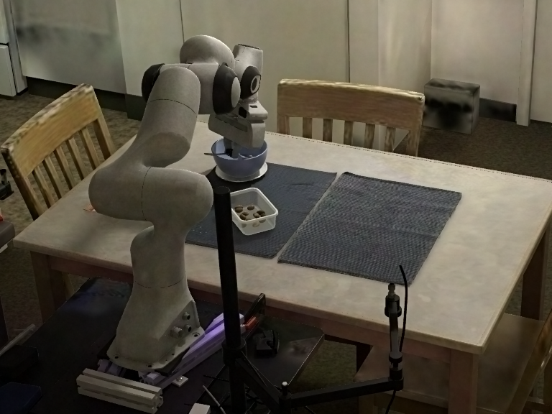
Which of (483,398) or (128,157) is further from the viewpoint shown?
(483,398)

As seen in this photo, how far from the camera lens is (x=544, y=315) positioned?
12.851ft

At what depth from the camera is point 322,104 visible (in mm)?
3450

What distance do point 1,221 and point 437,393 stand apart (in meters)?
1.517

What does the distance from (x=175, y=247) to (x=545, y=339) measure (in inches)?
33.56

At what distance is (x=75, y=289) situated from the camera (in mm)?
4172

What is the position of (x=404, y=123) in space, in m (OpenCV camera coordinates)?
(0.356, -0.230, 3.373)

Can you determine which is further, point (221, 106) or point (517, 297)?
point (517, 297)

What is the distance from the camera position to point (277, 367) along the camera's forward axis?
257.4 centimetres

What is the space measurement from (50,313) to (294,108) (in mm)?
906

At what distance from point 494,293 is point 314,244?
0.461 meters

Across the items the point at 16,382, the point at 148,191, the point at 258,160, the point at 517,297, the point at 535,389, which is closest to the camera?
the point at 148,191

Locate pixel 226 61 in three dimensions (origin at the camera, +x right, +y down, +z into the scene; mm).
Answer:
(-112, -330, 2752)

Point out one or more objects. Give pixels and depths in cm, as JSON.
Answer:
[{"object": "blue placemat", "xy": [414, 216], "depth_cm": 303.0}, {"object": "chair", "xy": [311, 100], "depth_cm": 345.4}]

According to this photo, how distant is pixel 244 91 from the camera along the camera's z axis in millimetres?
3018

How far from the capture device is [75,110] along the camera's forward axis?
11.213ft

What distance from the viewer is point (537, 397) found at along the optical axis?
140.60 inches

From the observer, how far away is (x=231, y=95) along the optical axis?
262.2cm
